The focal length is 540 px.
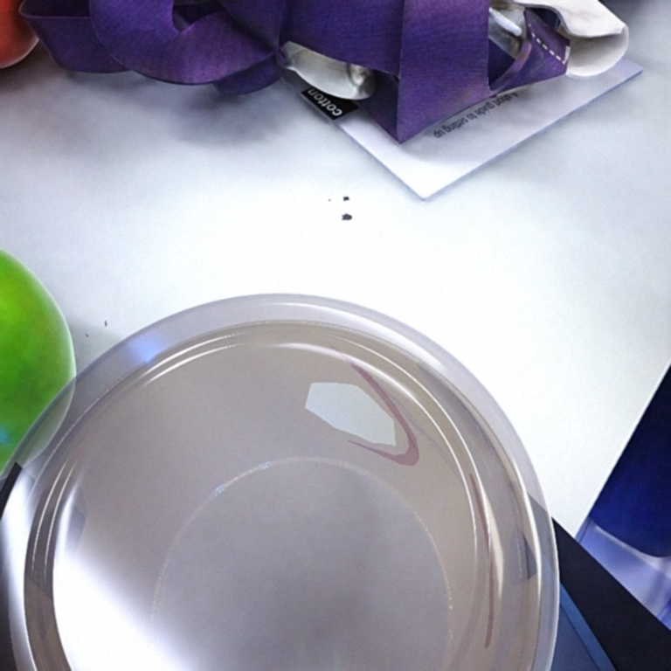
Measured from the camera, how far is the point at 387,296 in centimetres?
23.2

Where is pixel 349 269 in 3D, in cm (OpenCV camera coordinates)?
(0.6, -2.9, 23.9)

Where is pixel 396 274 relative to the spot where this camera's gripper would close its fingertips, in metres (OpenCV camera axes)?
(0.035, -0.056, 0.137)

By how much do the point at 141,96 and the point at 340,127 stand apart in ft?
0.382

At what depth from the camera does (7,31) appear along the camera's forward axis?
28.9 centimetres

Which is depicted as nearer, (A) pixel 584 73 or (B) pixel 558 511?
(B) pixel 558 511

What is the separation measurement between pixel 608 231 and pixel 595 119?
0.080m

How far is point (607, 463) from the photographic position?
193mm

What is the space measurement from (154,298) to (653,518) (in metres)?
0.756

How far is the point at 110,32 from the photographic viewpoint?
243mm

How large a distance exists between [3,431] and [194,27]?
0.205 meters

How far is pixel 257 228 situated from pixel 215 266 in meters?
0.028

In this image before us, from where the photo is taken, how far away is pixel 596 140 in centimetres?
28.0

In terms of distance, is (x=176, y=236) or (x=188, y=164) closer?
(x=176, y=236)

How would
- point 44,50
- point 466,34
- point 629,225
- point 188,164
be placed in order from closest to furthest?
point 466,34
point 629,225
point 188,164
point 44,50

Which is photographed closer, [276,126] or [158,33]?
[158,33]

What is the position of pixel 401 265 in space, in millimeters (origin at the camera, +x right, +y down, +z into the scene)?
(29, -31, 240)

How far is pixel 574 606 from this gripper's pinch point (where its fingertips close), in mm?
50

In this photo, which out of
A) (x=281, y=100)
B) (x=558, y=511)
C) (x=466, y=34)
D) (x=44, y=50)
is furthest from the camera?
(x=44, y=50)

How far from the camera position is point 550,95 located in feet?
0.964

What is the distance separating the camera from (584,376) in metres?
0.210

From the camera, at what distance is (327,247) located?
246 mm

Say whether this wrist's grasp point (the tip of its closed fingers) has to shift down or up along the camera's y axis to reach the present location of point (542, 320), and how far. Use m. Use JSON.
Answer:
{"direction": "up", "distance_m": 0.036}

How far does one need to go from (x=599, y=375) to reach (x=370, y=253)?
10.7cm

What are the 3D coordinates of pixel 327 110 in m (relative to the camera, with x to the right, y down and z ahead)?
(-0.004, -0.118, 0.284)

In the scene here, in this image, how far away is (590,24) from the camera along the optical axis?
0.851 ft

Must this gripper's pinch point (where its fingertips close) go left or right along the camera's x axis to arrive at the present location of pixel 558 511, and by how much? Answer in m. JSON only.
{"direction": "right", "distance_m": 0.085}
